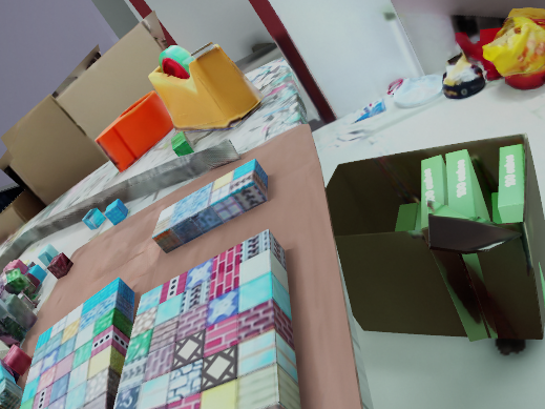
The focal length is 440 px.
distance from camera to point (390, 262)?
0.809 m
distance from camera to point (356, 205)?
1.078 m
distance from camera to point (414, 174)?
0.951 m
